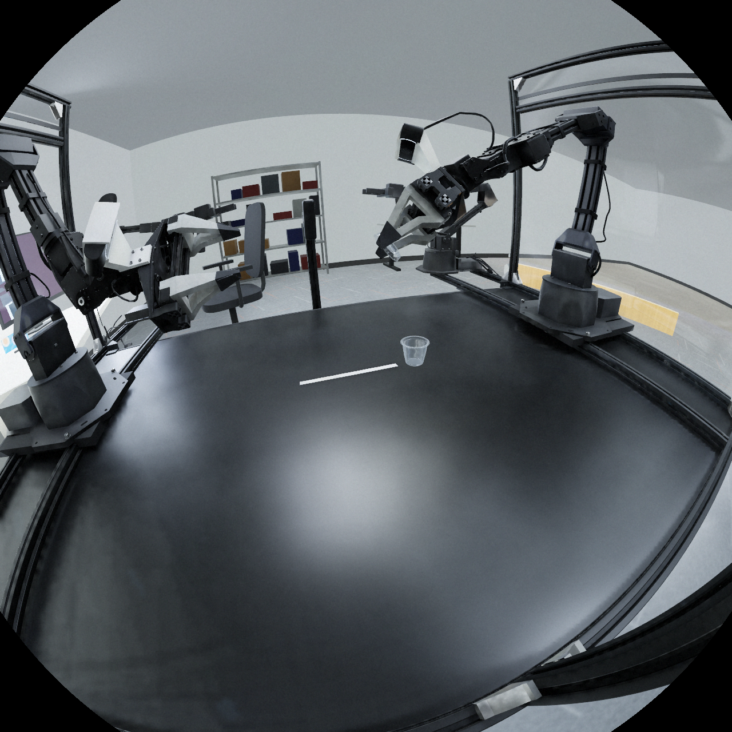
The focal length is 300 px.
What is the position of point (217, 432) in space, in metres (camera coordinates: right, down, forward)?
(-0.182, 0.081, 0.335)

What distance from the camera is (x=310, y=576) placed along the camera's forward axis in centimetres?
18.6

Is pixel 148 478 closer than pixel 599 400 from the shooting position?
Yes

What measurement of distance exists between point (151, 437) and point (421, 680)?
15.46 inches

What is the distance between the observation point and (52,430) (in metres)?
0.266

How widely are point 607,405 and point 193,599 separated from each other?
0.516m

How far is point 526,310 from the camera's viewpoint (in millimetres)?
555

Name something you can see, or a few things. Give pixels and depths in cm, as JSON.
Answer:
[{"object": "clear plastic cup", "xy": [417, 349], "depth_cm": 43.1}]

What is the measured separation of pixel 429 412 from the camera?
35.5 cm

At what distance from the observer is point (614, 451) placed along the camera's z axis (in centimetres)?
25.8

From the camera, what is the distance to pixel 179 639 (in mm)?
125

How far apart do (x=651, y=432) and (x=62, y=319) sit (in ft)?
2.821

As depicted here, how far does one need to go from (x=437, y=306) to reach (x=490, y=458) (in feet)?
1.569

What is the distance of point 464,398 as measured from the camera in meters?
0.375

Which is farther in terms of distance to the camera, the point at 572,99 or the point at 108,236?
the point at 572,99

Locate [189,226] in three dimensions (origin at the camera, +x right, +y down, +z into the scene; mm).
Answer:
(-210, -166, 293)

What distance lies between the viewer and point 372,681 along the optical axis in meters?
0.114
